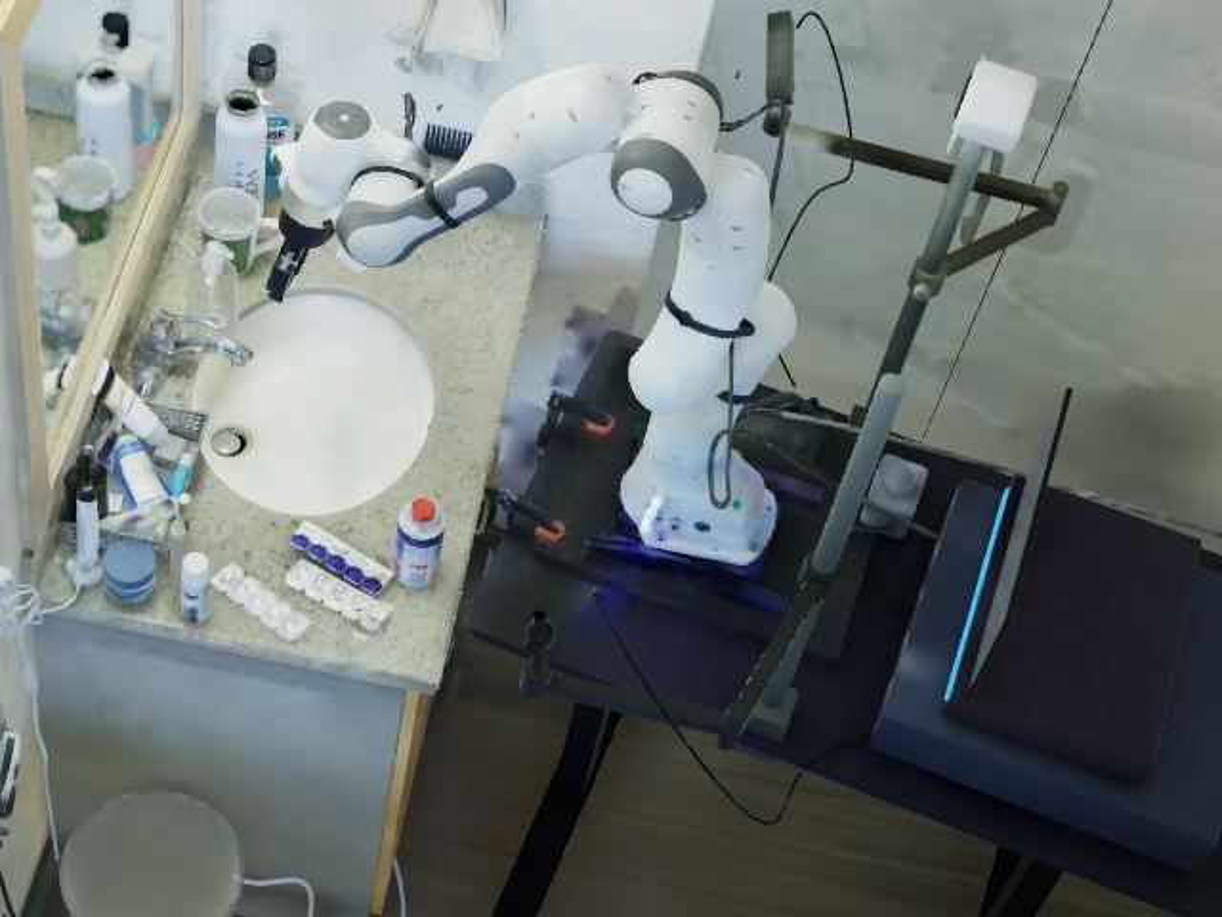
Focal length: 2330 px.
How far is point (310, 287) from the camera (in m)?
3.51
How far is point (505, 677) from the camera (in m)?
4.20
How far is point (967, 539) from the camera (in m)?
3.31
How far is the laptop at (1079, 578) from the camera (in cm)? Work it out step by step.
Actual size ≈ 28.8 cm
Edges: (987, 552), (1187, 610)
Apparent size = sqrt((1187 - 987)^2 + (610 - 552)^2) = 208 px
Depth = focal length * actual size / apparent size = 2330 * 28.8 / 208 = 322.6 cm
